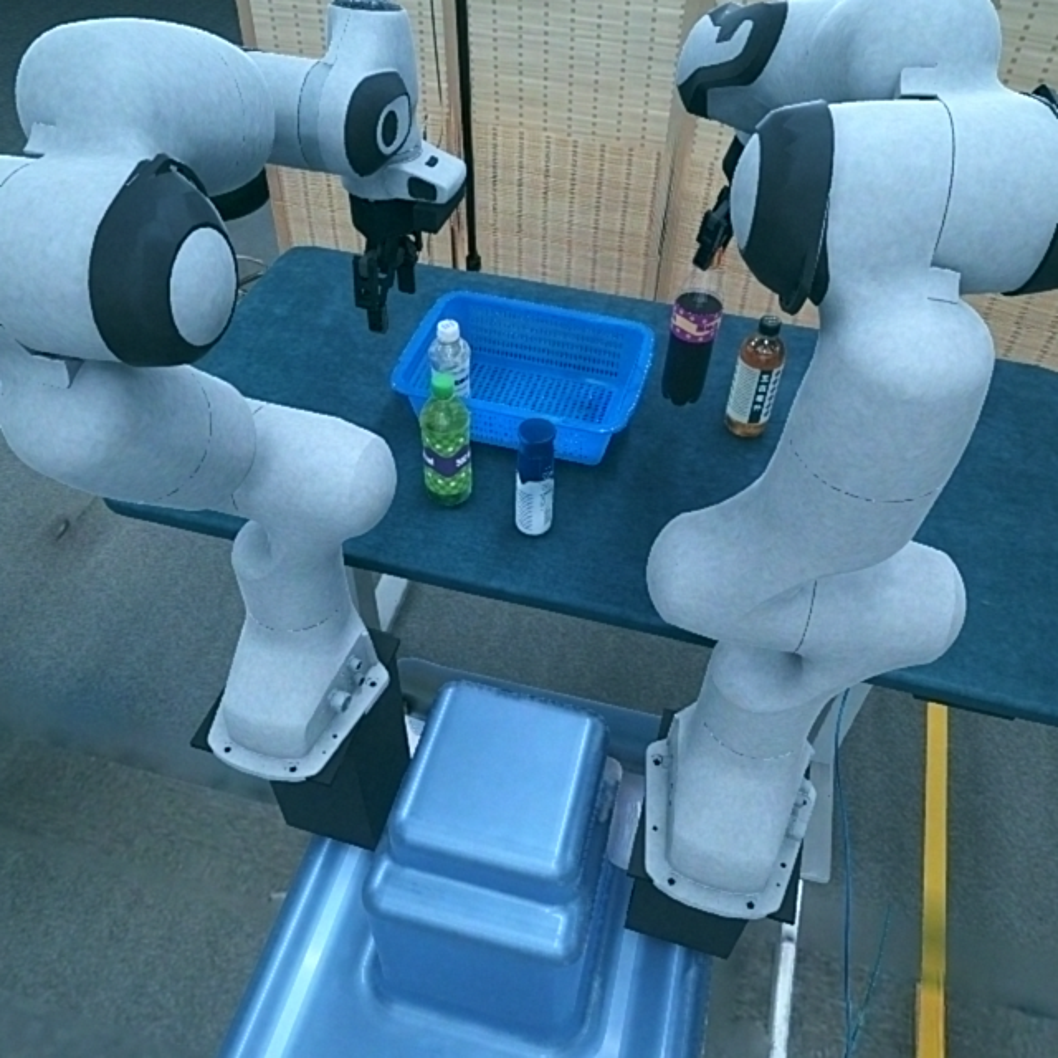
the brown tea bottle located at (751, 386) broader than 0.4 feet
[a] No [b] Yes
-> a
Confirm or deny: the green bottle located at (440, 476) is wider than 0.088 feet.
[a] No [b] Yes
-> b
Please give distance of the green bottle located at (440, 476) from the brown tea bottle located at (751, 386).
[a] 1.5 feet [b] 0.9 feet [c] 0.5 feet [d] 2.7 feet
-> a
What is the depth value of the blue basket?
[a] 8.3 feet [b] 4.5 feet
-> b
